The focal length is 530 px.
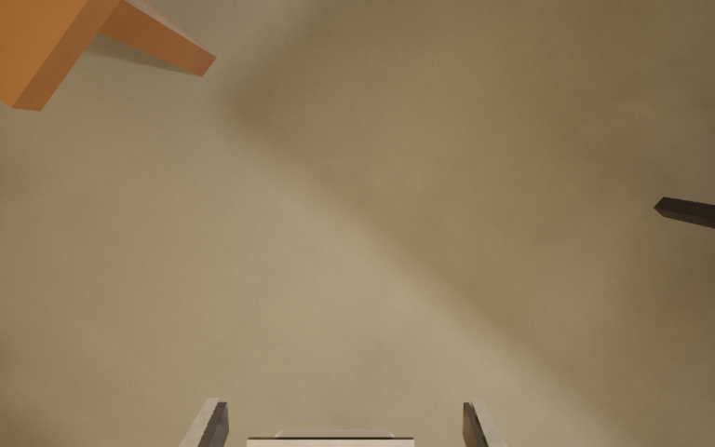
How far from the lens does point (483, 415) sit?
0.18m

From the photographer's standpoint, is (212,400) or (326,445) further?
(212,400)

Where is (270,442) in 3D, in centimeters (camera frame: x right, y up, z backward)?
(-1.4, -3.5, -8.6)

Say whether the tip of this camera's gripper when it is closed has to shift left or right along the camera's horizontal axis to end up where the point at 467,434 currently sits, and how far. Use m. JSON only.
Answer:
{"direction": "right", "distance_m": 0.041}

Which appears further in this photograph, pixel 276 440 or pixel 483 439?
pixel 483 439

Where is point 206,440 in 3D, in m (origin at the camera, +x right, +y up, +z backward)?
(-0.047, -0.067, -0.164)

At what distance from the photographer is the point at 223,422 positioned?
0.593 ft

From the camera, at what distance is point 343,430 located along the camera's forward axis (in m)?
0.10

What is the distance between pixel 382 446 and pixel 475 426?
9.6 cm

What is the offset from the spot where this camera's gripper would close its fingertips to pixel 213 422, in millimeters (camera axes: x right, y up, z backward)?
(-42, 3, 14)

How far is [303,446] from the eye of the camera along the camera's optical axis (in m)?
0.09

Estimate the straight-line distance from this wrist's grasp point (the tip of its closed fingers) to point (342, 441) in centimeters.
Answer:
10.6

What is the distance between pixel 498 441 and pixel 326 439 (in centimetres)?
9.6

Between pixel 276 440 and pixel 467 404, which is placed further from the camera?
pixel 467 404

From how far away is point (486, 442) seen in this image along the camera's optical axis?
0.536 ft

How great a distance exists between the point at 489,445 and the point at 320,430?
0.08 meters

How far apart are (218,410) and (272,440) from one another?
0.10 metres

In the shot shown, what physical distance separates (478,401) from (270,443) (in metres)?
0.12

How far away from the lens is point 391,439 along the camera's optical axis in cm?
8.7

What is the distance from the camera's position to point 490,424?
0.563 feet

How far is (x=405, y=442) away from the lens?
86 millimetres

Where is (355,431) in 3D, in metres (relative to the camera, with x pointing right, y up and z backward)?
(0.000, -0.039, -0.100)

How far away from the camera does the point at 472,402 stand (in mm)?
184

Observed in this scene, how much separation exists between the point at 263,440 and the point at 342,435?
0.056ft
